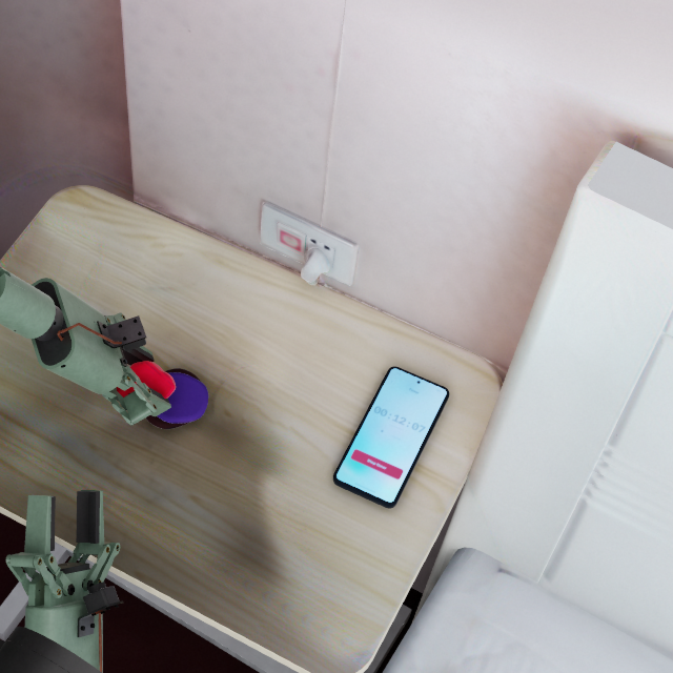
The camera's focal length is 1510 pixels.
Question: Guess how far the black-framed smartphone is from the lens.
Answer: Approx. 1.66 m

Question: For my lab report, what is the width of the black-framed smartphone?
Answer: Approx. 0.07 m

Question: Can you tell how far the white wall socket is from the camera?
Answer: Approx. 1.72 m

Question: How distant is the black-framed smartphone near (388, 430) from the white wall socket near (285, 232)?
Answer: Approx. 0.26 m

